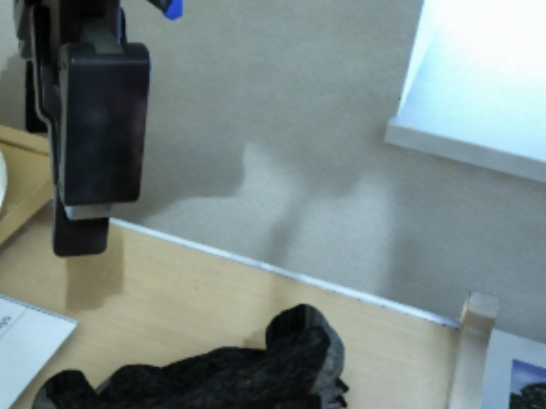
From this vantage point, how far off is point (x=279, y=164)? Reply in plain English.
Maybe 68.1 centimetres.

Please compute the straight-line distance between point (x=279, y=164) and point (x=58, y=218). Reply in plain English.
Somewhere around 38.0 centimetres.

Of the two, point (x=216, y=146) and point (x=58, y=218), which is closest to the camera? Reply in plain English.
It's point (x=58, y=218).

